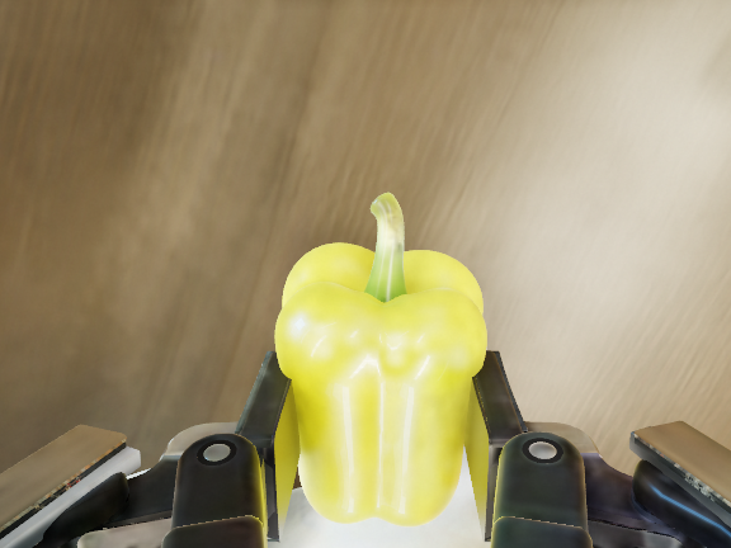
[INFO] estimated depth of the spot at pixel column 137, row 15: 19.1 cm
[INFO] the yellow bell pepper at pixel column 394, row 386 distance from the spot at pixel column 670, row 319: 12.3 cm
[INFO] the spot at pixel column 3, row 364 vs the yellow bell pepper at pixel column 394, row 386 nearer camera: the yellow bell pepper at pixel column 394, row 386
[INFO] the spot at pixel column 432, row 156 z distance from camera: 19.9 cm
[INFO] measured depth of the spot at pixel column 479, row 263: 20.8 cm
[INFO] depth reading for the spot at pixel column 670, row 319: 21.0 cm
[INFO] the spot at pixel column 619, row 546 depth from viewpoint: 9.7 cm
